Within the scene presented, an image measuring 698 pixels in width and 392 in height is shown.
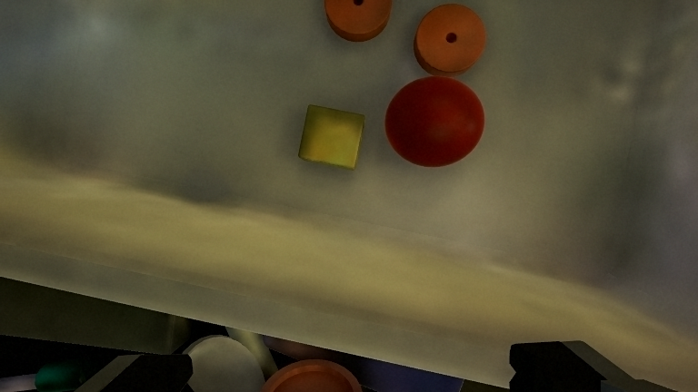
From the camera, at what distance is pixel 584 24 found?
19.6 centimetres

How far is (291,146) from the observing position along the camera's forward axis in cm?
20.2

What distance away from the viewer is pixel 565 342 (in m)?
0.077

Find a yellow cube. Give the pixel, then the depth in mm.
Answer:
(344,131), 184 mm

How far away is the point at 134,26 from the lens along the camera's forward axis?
0.205 meters

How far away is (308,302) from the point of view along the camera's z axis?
10.7 centimetres

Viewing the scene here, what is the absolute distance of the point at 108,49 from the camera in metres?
0.206

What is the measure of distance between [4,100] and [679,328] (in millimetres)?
318

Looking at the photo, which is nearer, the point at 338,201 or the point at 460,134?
the point at 460,134

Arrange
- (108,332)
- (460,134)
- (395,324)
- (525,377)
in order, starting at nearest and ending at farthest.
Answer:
1. (525,377)
2. (395,324)
3. (460,134)
4. (108,332)

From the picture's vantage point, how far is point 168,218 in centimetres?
15.5

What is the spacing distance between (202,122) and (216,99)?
0.050ft

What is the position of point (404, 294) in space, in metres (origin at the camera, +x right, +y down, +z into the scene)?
(0.019, 0.034, 0.125)

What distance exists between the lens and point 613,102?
0.639 feet

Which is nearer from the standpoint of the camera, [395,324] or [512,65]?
[395,324]

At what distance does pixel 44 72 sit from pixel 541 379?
255 mm

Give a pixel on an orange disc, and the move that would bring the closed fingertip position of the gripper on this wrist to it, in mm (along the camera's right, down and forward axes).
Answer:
[461,41], offset (58, -122, 104)

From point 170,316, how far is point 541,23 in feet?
0.825

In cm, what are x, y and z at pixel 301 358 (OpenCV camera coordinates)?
(-2.5, 8.6, 19.0)
